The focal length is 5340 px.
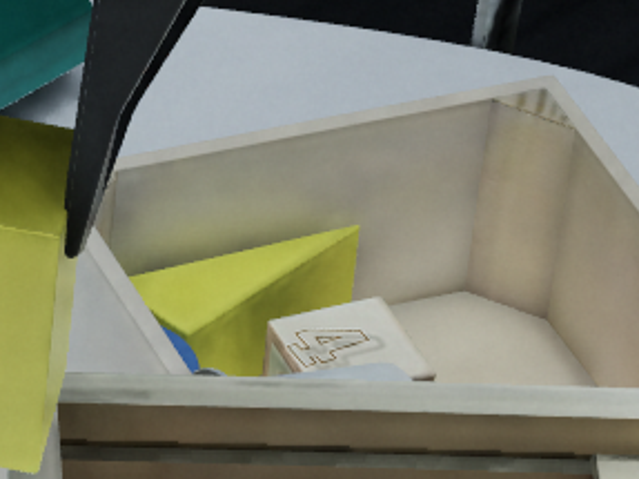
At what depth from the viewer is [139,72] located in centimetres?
91.5

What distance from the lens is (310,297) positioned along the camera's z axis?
1.26m

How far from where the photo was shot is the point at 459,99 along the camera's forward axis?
4.125 feet

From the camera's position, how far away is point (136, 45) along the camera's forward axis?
0.91 metres

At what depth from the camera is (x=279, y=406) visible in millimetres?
1037

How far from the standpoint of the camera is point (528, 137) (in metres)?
1.26

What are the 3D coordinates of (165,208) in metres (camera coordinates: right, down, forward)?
(-0.036, -0.007, 1.237)

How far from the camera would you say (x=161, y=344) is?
117.5 cm

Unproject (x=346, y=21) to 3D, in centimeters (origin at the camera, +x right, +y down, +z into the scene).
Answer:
(1.3, -10.5, 258.3)

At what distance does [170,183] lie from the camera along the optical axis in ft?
4.05

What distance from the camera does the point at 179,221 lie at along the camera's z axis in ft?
4.08

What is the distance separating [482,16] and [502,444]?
0.34m

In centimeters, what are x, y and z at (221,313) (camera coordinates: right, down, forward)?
(-2.3, 1.7, 123.4)
